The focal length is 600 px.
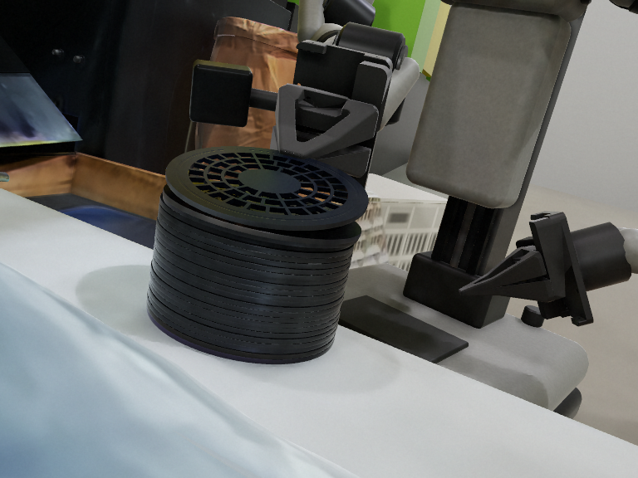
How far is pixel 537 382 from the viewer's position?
2.874 feet

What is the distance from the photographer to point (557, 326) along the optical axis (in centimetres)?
182.9

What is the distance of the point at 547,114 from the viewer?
40.01 inches

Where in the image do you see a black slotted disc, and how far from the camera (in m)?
[267, 180], 0.298 m

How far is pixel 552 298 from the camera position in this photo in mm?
527

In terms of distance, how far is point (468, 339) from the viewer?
3.173 feet

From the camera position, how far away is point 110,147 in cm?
104.0

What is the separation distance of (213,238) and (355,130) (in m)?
0.145

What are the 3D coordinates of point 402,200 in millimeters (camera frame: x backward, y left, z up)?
(-1671, -232, 107)

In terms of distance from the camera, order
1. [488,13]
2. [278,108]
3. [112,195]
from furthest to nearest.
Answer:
[112,195]
[488,13]
[278,108]

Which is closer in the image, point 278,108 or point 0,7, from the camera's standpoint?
point 278,108

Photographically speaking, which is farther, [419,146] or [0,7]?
[0,7]

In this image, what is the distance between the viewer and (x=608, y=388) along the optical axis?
1.439m

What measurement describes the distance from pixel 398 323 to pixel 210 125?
1.766ft

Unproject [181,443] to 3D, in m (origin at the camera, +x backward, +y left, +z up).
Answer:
(-0.117, 0.027, -0.040)

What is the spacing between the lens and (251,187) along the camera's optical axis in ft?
0.936

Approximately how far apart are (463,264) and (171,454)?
97.7 centimetres

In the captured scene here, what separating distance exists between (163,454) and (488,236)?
0.962m
